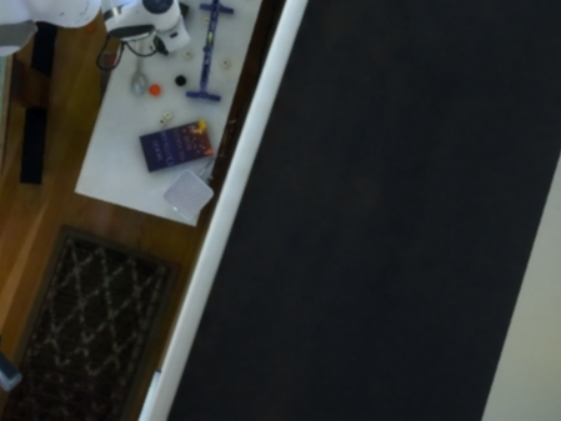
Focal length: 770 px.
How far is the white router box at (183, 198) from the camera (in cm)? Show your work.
Real size ≈ 10.6 cm
Edges: (174, 209), (201, 180)
Size in pixels = √((201 − 174)² + (209 − 180)²) = 40 px
Distance from the camera = focal length × real size ÷ size in pixels = 770 × 10.6 ÷ 40 = 204.1 cm
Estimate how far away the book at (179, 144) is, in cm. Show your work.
Real size ≈ 19.0 cm
Edges: (143, 155), (208, 137)
Size in pixels = √((208 − 143)² + (155 − 137)²) = 67 px
Distance from the camera = focal length × real size ÷ size in pixels = 770 × 19.0 ÷ 67 = 218.4 cm
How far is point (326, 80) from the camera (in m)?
2.91
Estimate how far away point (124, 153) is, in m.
2.21
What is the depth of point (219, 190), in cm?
283.0
